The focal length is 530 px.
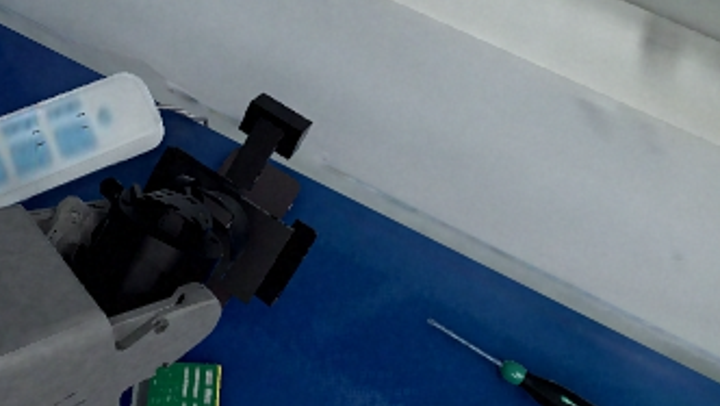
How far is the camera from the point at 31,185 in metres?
0.408

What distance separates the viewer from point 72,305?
181mm

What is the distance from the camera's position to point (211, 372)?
42.1 centimetres

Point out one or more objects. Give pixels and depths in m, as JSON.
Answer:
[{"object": "white power strip", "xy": [122, 111], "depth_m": 0.450}]

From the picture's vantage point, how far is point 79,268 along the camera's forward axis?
0.222 m

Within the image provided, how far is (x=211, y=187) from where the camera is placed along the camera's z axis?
0.367 meters

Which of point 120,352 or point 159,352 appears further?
point 159,352

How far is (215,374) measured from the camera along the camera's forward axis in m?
0.421

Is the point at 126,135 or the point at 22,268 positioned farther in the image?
the point at 126,135

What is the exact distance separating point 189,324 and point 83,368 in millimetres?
52

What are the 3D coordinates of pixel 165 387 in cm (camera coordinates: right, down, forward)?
(-17.6, 15.1, 40.6)

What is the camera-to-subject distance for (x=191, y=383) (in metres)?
0.413

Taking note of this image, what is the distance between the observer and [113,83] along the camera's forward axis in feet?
1.496

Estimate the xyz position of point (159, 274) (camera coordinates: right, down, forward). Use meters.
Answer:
(-0.102, 0.034, 0.227)

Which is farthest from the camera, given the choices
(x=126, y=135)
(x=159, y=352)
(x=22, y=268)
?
(x=126, y=135)

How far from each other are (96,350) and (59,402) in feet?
0.084

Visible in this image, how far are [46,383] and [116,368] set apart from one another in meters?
0.031

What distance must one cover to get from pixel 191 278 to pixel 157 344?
0.112 ft
